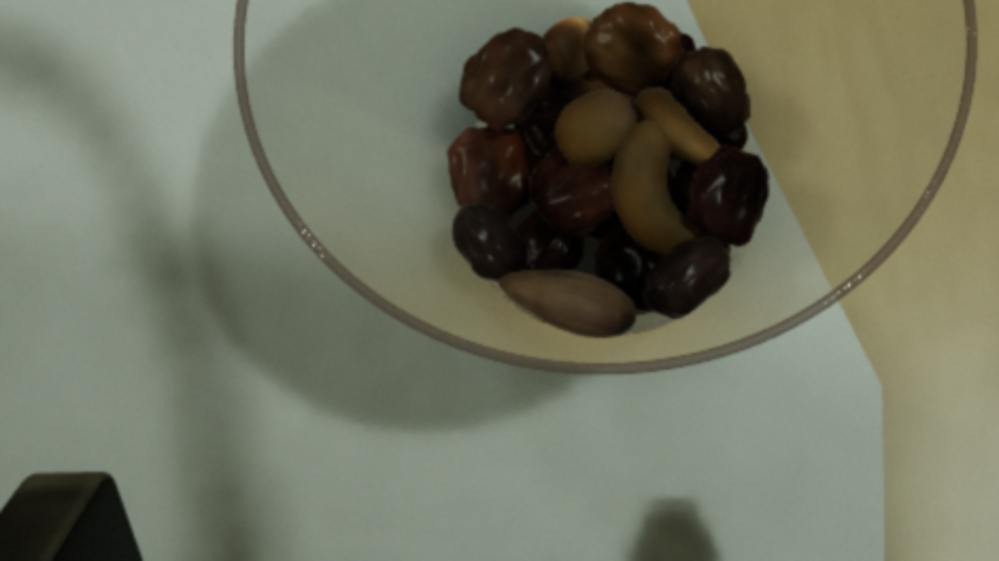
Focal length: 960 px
<question>Is 20 mm more than the distance from the fingertips to the almond at <589, 315>?
A: No B: Yes</question>
<answer>A</answer>
<question>As seen by the hand camera, should the hand move up or down to line up on the raisin at <727, 96>?
A: up B: down</question>
<answer>A</answer>
<question>in gripper frame, up/down to point <49, 83> (millimetres)?</question>
<answer>up: 4 mm</answer>
<question>Looking at this frame, should the TCP go left to align with the raisin at <727, 96>?
A: Yes B: No</question>
<answer>B</answer>
<question>What forward advance puts the fingertips level with the raisin at <727, 96>?
A: 106 mm B: 154 mm C: 73 mm D: 50 mm</question>
<answer>C</answer>
<question>How big is the sideways gap from the hand to the cashew at <651, 230>, and which way (millimetres)?</question>
<answer>right: 10 mm</answer>
